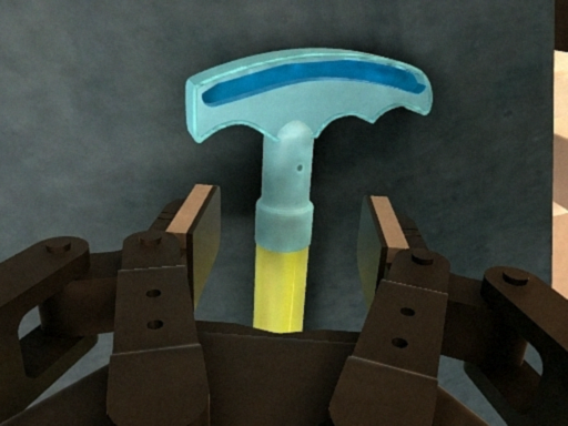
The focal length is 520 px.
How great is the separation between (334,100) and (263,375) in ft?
0.316

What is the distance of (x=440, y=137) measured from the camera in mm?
181

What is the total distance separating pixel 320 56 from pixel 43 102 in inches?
3.38

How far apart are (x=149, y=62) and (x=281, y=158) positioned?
0.051 meters

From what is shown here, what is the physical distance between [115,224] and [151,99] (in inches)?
1.79

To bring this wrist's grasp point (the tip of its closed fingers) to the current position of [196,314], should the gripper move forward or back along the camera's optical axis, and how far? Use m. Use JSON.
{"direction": "forward", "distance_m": 0.041}

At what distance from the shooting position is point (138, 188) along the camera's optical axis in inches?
6.85

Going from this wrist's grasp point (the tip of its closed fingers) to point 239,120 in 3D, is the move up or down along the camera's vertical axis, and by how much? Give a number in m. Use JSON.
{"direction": "up", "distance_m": 0.030}

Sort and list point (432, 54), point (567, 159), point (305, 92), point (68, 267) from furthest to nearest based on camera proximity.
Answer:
1. point (567, 159)
2. point (432, 54)
3. point (305, 92)
4. point (68, 267)

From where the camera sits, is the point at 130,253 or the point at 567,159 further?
the point at 567,159

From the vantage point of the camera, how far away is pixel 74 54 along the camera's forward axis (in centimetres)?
15.5

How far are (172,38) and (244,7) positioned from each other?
0.024 metres

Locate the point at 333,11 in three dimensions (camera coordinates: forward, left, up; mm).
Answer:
(160, -15, 62)

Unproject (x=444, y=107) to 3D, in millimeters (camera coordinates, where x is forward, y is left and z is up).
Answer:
(177, -55, 36)

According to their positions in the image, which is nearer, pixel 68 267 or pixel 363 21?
pixel 68 267

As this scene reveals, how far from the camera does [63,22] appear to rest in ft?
0.497

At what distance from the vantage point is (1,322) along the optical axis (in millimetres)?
90

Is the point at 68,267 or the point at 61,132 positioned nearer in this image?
the point at 68,267

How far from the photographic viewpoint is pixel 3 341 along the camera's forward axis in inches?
3.60

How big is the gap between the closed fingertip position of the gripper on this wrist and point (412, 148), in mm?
57

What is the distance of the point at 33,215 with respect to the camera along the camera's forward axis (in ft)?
0.567

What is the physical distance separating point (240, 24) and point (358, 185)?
6.8 cm

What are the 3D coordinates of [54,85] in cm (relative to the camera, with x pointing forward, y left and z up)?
(15.8, 7.0, 3.9)

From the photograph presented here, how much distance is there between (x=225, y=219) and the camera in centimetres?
18.3

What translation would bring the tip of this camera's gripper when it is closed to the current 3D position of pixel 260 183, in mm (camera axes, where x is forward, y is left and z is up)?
(23, 10, 14)

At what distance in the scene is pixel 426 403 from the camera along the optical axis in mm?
63

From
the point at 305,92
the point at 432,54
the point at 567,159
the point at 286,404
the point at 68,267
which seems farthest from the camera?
the point at 567,159
